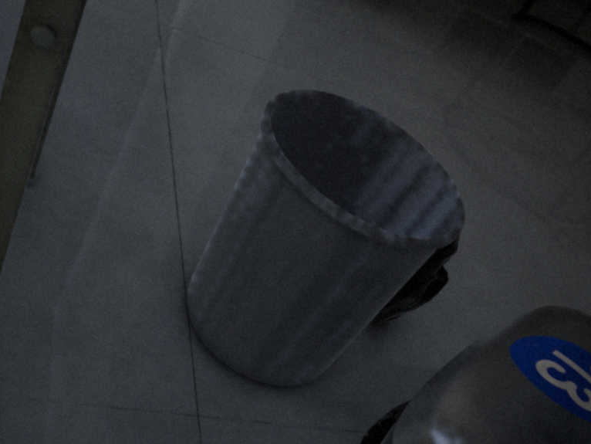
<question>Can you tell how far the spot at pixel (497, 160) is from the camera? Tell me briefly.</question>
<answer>The depth is 151.3 centimeters.</answer>
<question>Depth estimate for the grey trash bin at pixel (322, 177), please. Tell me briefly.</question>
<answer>Around 81.4 centimeters.</answer>
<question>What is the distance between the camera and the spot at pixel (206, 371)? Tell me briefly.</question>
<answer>72.3 centimeters from the camera.</answer>
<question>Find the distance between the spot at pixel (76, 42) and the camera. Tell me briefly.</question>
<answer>Around 107.0 centimeters.</answer>
